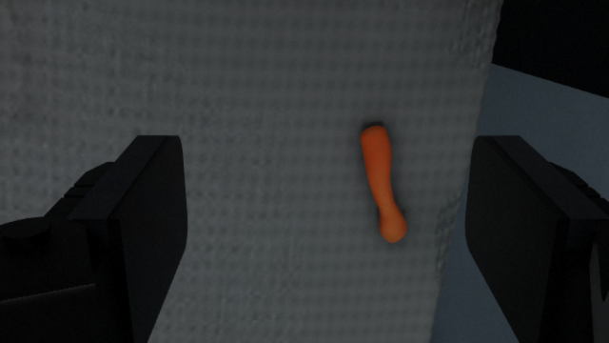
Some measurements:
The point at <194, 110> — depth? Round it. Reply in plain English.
The z-distance from the camera to the point at <194, 110> is 36 centimetres.

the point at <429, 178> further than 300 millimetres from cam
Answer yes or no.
yes

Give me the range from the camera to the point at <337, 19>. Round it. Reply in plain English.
The camera is separated from the point at <337, 19> by 35 centimetres.

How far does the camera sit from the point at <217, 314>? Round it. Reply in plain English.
Seen from the camera, the point at <217, 314> lies at a depth of 40 centimetres.

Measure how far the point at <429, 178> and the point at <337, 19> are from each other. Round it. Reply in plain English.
Taking depth into account, the point at <429, 178> and the point at <337, 19> are 11 centimetres apart.

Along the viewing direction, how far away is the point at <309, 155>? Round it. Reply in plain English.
In camera coordinates, the point at <309, 155> has a depth of 37 centimetres.

